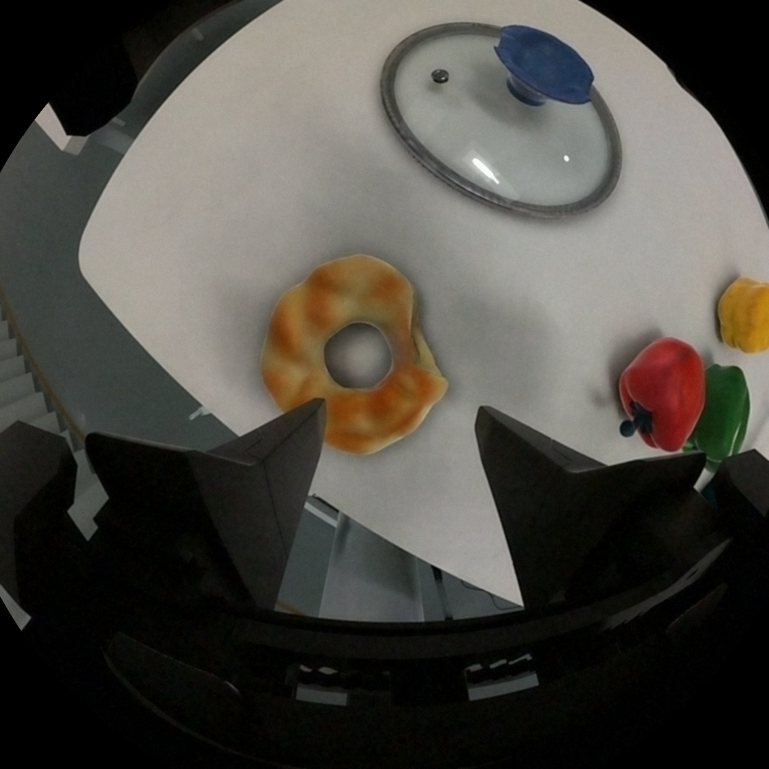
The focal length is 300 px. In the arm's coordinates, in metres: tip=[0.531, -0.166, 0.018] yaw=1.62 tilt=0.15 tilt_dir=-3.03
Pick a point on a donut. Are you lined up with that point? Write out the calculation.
Donut: at (402, 404)
Spot straight below the gripper: (398, 387)
Error right in the picture ≈ 0.003 m
Error up in the picture ≈ -0.007 m
Picture right, in the arm's axes = (cos(yaw), sin(yaw)) = (cos(1.62), sin(1.62)) = (-0.049, 0.999)
Picture up, in the arm's axes = (-sin(yaw), cos(yaw)) = (-0.999, -0.049)
Move = error right * picture right + error up * picture up = 0.003 * (-0.049, 0.999) + (-0.007) * (-0.999, -0.049) = (0.007, 0.003) m
Goal = tip + move = (0.531, -0.166) + (0.007, 0.003) = (0.538, -0.163) m
Length of the move = sqrt(0.007^2 + 0.003^2) = 0.008 m
Lined up (within 0.02 m)? 0.008 < 0.02, so yes
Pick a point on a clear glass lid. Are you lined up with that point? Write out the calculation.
Clear glass lid: at (555, 139)
Spot straight below the gripper: (398, 387)
Error right in the picture ≈ 0.083 m
Error up in the picture ≈ 0.152 m
Picture right, in the arm's axes = (cos(yaw), sin(yaw)) = (cos(1.62), sin(1.62)) = (-0.049, 0.999)
Picture up, in the arm's axes = (-sin(yaw), cos(yaw)) = (-0.999, -0.049)
Move = error right * picture right + error up * picture up = 0.083 * (-0.049, 0.999) + 0.152 * (-0.999, -0.049) = (-0.156, 0.075) m
Goal = tip + move = (0.531, -0.166) + (-0.156, 0.075) = (0.375, -0.091) m
Length of the move = sqrt((-0.156)^2 + 0.075^2) = 0.173 m
Lined up (within 0.02 m)? 0.173 >= 0.02, so no
